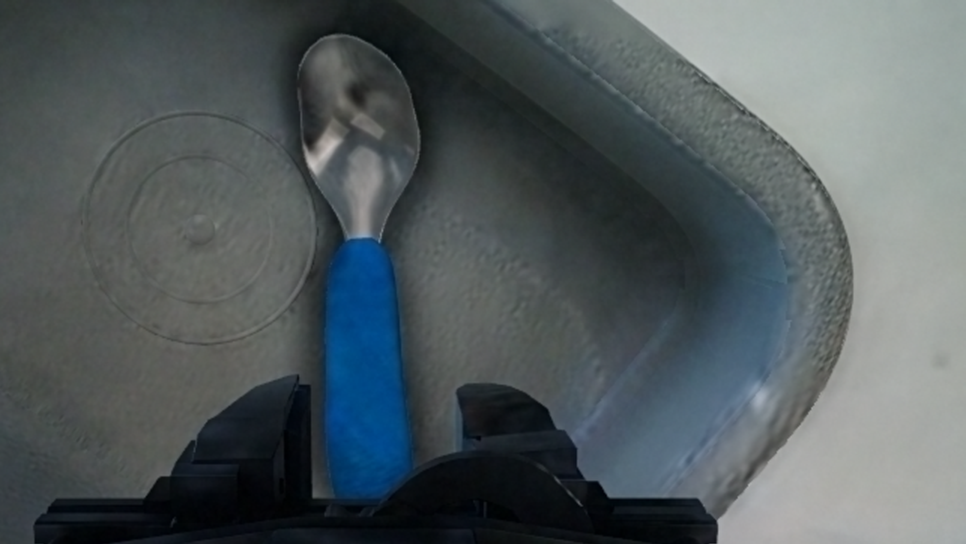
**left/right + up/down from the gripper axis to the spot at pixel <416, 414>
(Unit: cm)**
Right: 0.9 cm, down: 1.5 cm

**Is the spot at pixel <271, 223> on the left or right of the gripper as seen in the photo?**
Left

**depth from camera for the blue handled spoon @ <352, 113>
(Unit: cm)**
24.9 cm

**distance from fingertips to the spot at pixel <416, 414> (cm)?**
7.8 cm

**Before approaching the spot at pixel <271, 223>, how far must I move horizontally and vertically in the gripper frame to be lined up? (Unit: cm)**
Left: 3.0 cm, up: 3.8 cm

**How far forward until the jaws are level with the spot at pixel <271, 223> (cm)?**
7.5 cm

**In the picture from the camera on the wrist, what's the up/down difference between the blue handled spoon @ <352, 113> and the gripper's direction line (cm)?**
Up: 6.6 cm

